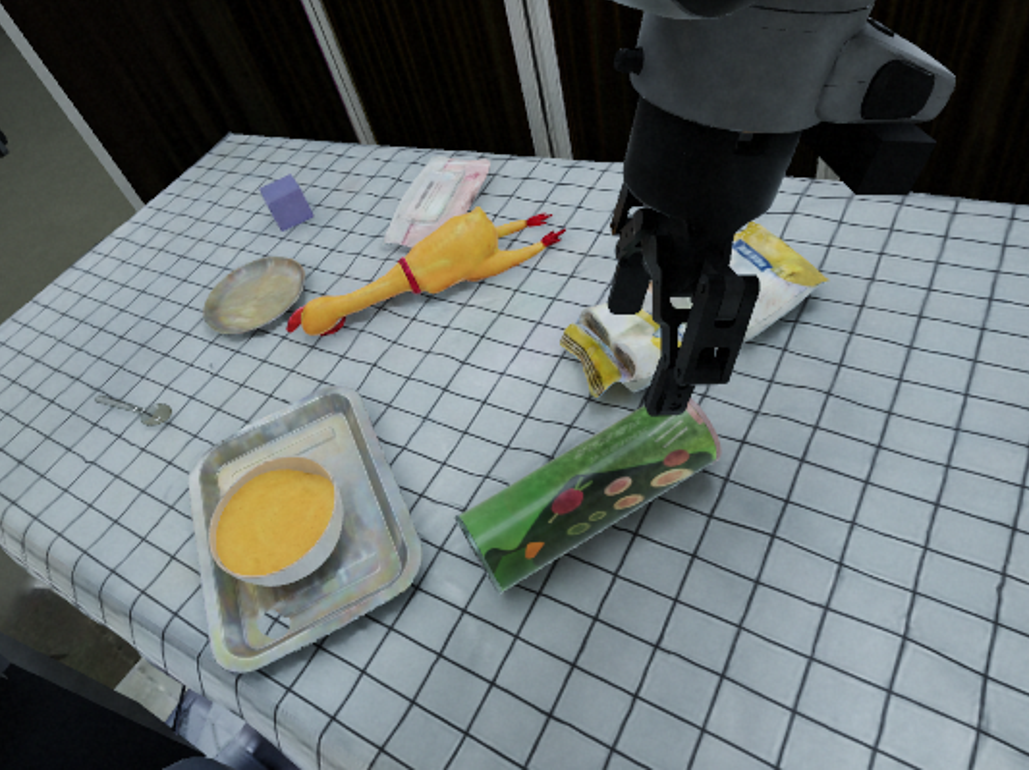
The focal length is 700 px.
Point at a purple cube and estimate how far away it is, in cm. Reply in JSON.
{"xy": [294, 211], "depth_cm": 95.1}
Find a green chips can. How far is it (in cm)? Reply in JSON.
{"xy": [506, 531], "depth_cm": 50.7}
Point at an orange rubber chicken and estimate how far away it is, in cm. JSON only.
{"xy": [433, 269], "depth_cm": 77.0}
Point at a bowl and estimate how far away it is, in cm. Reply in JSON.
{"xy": [329, 539], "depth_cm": 56.1}
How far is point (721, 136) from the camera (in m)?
0.295
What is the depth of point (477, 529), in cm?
51.1
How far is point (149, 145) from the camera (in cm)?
132.5
